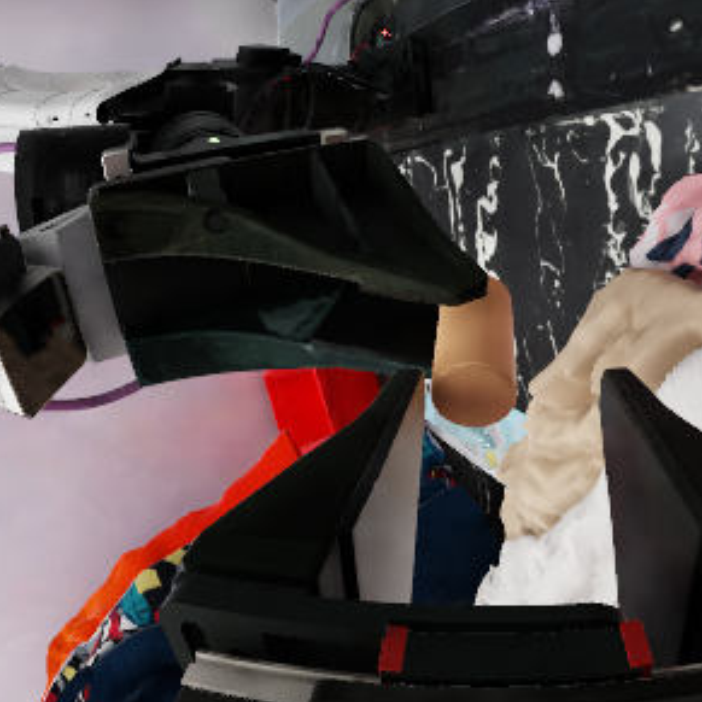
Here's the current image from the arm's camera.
the tan cylinder @ [469, 343] / pixel [379, 68] distance: 15.5 inches
pixel [461, 589] camera distance: 17.9 inches
the tan cylinder @ [469, 343] camera range: 5.4 inches
closest to lens, pixel [153, 510] or pixel [510, 73]: pixel [510, 73]
